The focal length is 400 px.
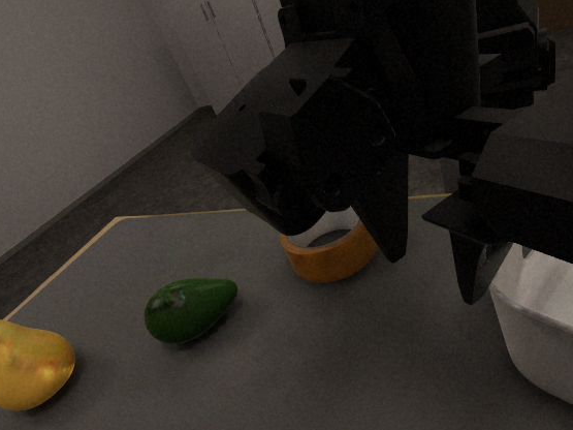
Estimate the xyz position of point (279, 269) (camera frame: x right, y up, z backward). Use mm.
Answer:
(-8, -61, -440)

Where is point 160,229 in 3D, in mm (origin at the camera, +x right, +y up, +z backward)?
(-199, -25, -636)

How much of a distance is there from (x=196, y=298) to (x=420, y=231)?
0.764 feet

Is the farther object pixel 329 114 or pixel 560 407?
pixel 560 407

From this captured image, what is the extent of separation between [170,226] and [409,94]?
55.6cm

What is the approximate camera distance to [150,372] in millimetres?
381

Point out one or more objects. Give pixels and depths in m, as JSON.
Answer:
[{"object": "yellow pear", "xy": [48, 356], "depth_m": 0.380}, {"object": "green avocado", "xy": [178, 317], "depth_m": 0.362}]

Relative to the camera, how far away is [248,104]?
13.7 centimetres

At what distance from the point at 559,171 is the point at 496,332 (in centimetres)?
23.1

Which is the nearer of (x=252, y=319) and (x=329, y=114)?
(x=329, y=114)

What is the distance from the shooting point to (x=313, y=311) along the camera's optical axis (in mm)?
367

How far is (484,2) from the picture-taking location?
0.366 m

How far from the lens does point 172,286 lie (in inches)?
14.87

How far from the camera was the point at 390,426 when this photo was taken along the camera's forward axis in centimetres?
25.5

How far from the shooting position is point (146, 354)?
15.94 inches

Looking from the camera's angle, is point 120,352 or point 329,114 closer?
point 329,114

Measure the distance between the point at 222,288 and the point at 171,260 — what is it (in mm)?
181

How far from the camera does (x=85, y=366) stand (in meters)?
0.425
